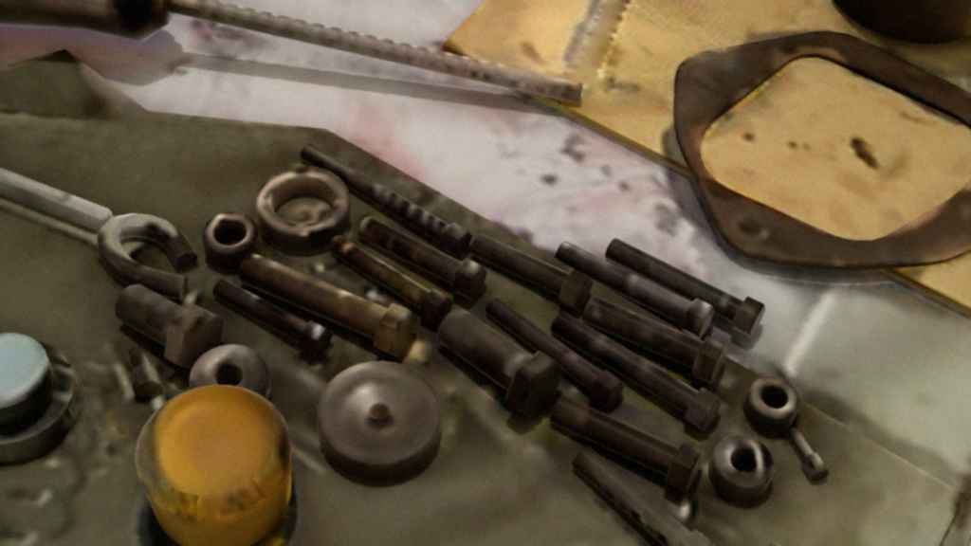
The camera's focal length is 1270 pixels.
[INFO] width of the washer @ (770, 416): 12 mm
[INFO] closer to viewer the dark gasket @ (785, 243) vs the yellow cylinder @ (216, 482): The yellow cylinder
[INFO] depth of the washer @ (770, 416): 290 mm
